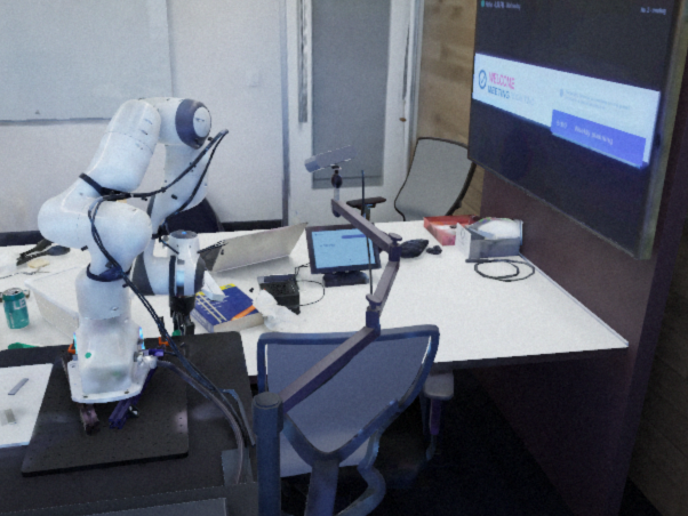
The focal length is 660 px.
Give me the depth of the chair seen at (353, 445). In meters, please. 1.63 m
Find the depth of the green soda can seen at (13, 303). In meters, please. 1.97 m
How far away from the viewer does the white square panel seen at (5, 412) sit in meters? 1.36 m
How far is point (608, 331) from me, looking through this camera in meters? 2.10 m
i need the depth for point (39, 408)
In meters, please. 1.38 m
